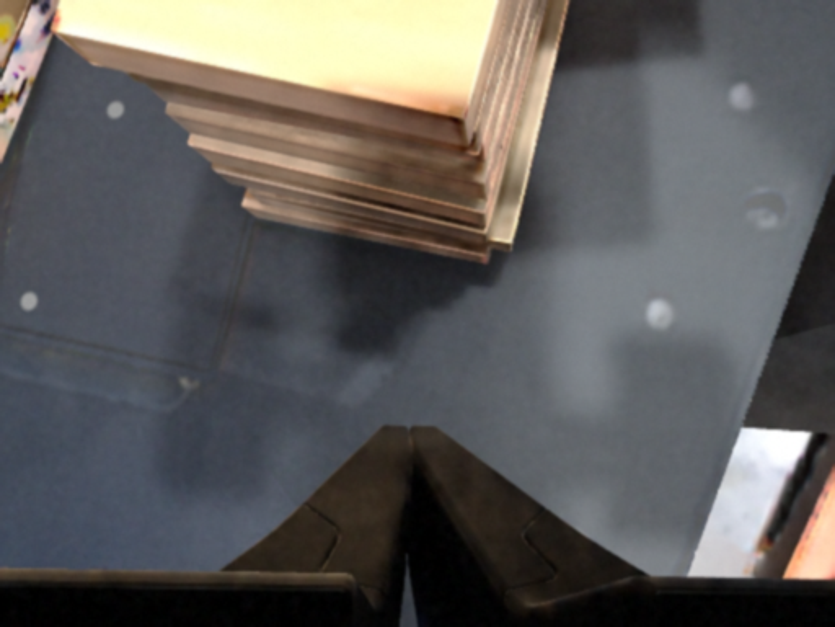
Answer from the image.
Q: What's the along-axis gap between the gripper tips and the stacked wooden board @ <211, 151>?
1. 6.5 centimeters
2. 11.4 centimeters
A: 2.
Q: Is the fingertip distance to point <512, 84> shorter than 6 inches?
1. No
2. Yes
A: 2.
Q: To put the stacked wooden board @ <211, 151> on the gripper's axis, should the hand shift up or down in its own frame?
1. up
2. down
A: 1.
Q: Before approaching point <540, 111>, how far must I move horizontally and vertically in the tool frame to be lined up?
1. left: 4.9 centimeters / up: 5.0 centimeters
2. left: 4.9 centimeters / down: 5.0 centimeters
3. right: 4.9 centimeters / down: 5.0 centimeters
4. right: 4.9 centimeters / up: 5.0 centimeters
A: 4.
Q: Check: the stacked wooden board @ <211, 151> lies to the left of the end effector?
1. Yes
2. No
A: 1.
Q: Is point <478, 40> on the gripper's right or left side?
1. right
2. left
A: 1.
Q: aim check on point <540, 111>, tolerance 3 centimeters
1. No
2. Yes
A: 1.
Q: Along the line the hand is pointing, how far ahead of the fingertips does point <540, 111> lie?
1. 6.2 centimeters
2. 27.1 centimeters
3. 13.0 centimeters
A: 3.
